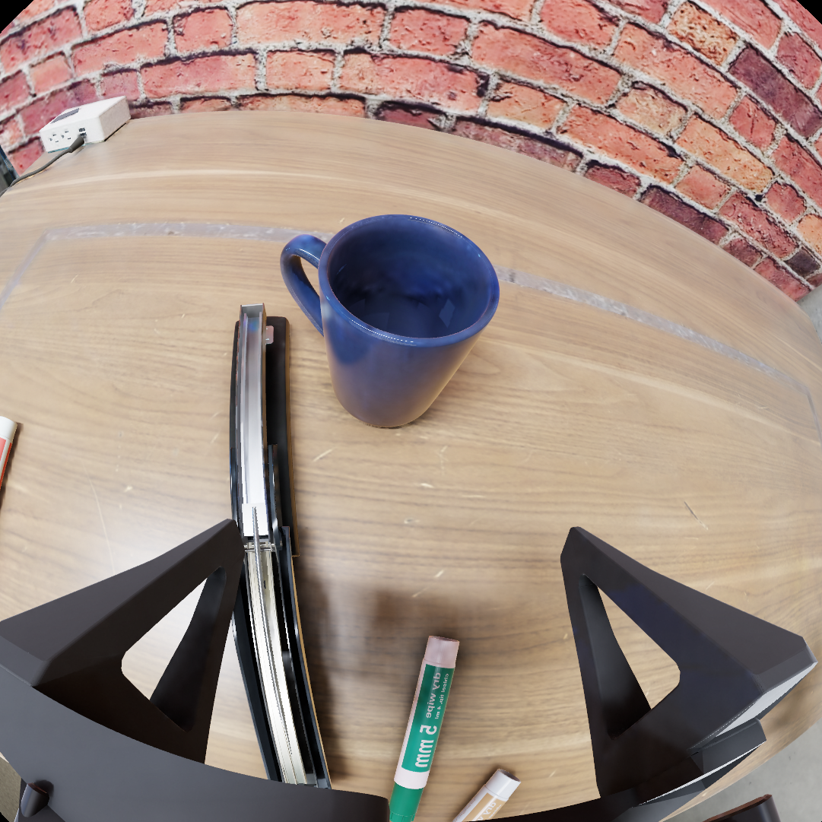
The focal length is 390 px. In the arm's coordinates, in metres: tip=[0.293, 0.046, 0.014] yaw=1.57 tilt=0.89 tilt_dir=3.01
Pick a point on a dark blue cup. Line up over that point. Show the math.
Dark blue cup: pixel (410, 277)
Where the gripper would land: (371, 561)
Offset right in the image ≈ 0.008 m
Offset up in the image ≈ 0.147 m
Image right, in the arm's axes = (cos(yaw), sin(yaw)) = (cos(1.57), sin(1.57)) = (0.001, 1.000)
Image up, in the arm's axes = (-sin(yaw), cos(yaw)) = (-1.000, 0.001)
Move = offset right × image right + offset up × image up = 0.008 × (0.001, 1.000) + 0.147 × (-1.000, 0.001) = (-0.147, 0.008) m
Goal = tip + move = (0.293, 0.046) + (-0.147, 0.008) = (0.146, 0.054) m
Distance to move = √((-0.147)² + 0.008²) = 0.147 m
Lined up before the move (within 0.02 m)? 0.147 ≥ 0.02, so no
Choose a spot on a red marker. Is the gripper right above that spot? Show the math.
Red marker: pixel (1, 445)
Where the gripper would land: (371, 561)
Offset right in the image ≈ -0.274 m
Offset up in the image ≈ 0.035 m
Image right, in the arm's axes = (cos(yaw), sin(yaw)) = (cos(1.57), sin(1.57)) = (0.001, 1.000)
Image up, in the arm's axes = (-sin(yaw), cos(yaw)) = (-1.000, 0.001)
Move = offset right × image right + offset up × image up = -0.274 × (0.001, 1.000) + 0.035 × (-1.000, 0.001) = (-0.035, -0.274) m
Goal = tip + move = (0.293, 0.046) + (-0.035, -0.274) = (0.258, -0.228) m
Distance to move = √((-0.035)² + (-0.274)²) = 0.276 m
Lined up (within 0.02 m)? 0.276 ≥ 0.02, so no
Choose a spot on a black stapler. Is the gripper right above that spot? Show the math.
Black stapler: pixel (261, 528)
Where the gripper would land: (371, 561)
Offset right in the image ≈ -0.057 m
Offset up in the image ≈ 0.010 m
Image right, in the arm's axes = (cos(yaw), sin(yaw)) = (cos(1.57), sin(1.57)) = (0.001, 1.000)
Image up, in the arm's axes = (-sin(yaw), cos(yaw)) = (-1.000, 0.001)
Move = offset right × image right + offset up × image up = -0.057 × (0.001, 1.000) + 0.010 × (-1.000, 0.001) = (-0.010, -0.057) m
Goal = tip + move = (0.293, 0.046) + (-0.010, -0.057) = (0.283, -0.011) m
Distance to move = √((-0.010)² + (-0.057)²) = 0.058 m
Lined up (within 0.02 m)? 0.058 ≥ 0.02, so no
